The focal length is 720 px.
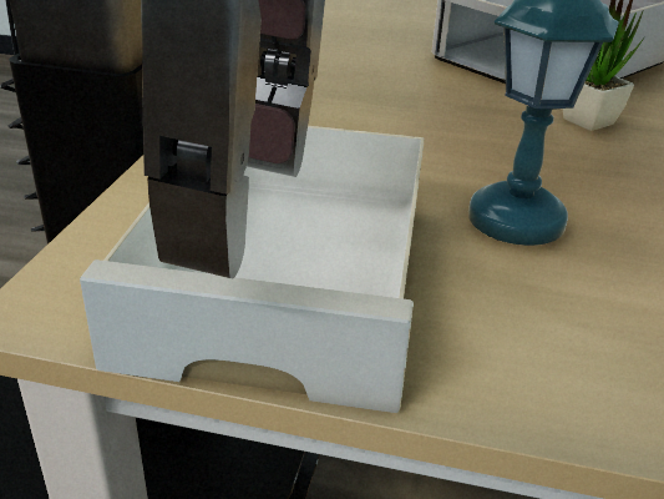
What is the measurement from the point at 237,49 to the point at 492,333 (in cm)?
27.6

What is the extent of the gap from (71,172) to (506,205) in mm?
503

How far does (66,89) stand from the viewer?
29.70 inches

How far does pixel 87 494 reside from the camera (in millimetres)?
497

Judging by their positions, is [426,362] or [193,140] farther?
[426,362]

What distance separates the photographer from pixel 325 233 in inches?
21.08

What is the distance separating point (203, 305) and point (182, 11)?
0.563ft

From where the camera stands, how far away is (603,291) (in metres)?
0.500

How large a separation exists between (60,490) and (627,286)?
0.423 meters

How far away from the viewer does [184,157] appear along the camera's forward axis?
28.0cm

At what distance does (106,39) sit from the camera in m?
0.724

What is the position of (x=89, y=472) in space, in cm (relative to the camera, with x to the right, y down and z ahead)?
(-16.3, 14.9, 48.2)

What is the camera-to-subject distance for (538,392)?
41.3 centimetres

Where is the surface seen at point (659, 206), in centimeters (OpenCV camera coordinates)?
(27.9, -3.7, 60.8)

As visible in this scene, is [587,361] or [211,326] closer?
[211,326]

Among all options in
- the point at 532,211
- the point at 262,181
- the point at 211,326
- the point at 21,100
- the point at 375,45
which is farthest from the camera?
the point at 375,45

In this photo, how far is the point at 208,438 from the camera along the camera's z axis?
1014mm
